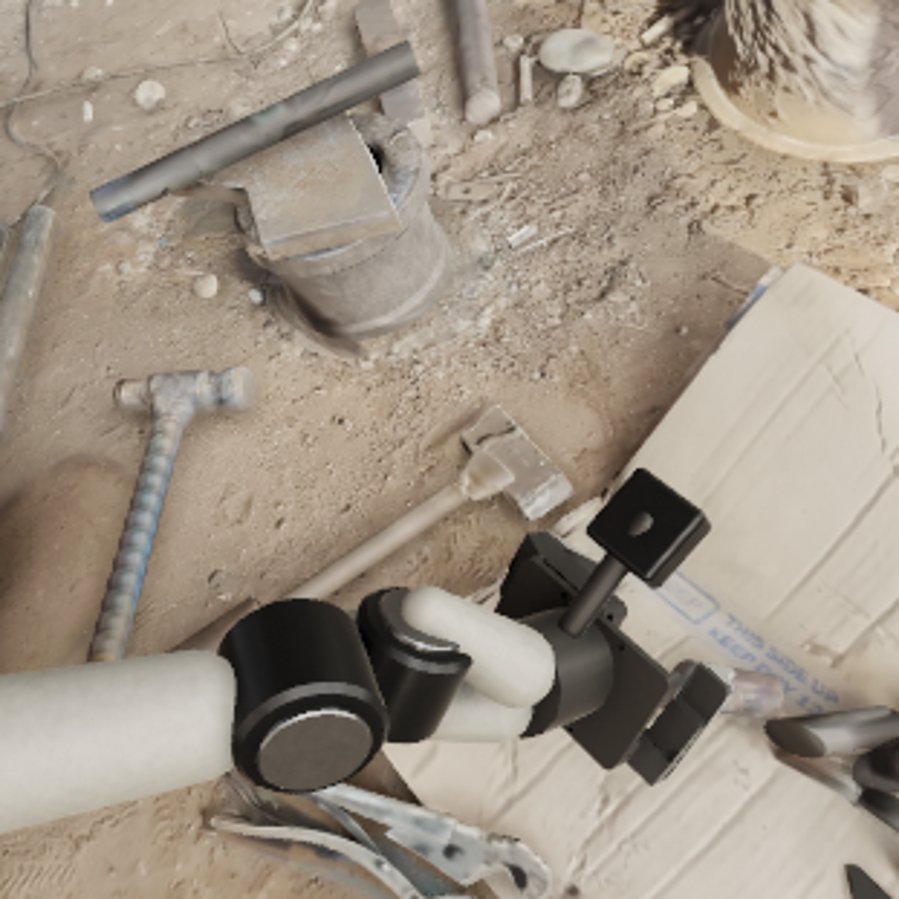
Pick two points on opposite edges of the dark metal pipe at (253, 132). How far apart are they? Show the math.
Actual span: about 27.7 cm
Opposite edges: (95, 208), (415, 56)
Span in the image = sqrt((415 - 95)^2 + (208 - 56)^2) = 354 px
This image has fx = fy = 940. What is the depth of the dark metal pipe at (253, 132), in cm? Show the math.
Depth = focal length * actual span / span in the image = 940 * 27.7 / 354 = 73.6 cm
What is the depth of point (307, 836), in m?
0.570
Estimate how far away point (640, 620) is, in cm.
59.9
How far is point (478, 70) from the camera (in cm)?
87.1
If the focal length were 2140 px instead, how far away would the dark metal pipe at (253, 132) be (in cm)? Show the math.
Depth = focal length * actual span / span in the image = 2140 * 27.7 / 354 = 167.5 cm
